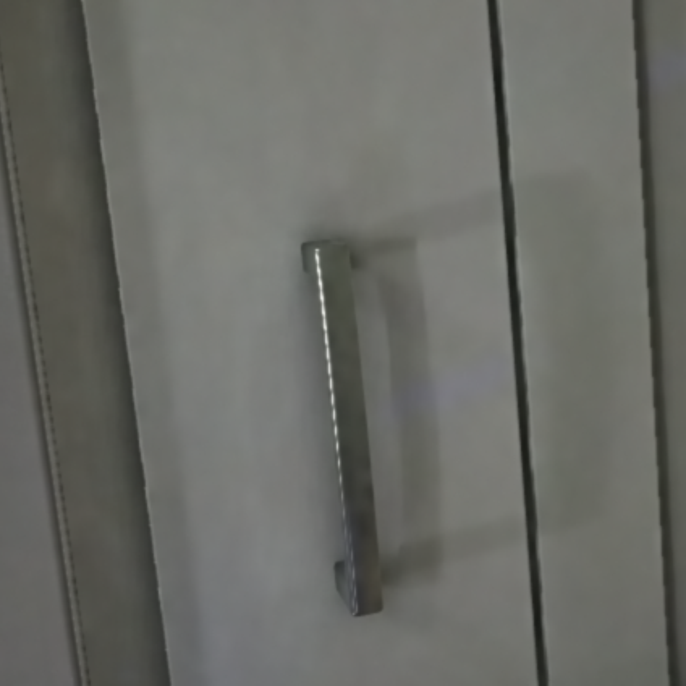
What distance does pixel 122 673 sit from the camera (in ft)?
1.423

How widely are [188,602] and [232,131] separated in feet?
0.640

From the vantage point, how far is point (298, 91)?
39.6 cm

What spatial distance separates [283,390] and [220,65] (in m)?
0.134

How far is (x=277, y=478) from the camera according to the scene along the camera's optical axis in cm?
41.8

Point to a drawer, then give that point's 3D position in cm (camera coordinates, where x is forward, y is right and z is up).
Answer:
(332, 42), at (39.6, -0.4, 12.1)

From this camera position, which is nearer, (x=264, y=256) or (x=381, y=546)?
(x=264, y=256)

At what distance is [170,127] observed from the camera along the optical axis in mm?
386

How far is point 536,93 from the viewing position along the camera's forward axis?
419mm

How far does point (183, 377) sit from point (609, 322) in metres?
0.189

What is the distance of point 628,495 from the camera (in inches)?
18.04

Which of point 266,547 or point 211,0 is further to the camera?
point 266,547

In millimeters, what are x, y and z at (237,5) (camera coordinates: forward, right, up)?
(385, -42, 133)

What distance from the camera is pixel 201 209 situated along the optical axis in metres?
0.394

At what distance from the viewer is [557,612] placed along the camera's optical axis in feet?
1.504

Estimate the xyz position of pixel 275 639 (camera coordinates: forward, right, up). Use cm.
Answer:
(42.8, -2.9, -12.7)

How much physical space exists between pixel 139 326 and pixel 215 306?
0.103 feet
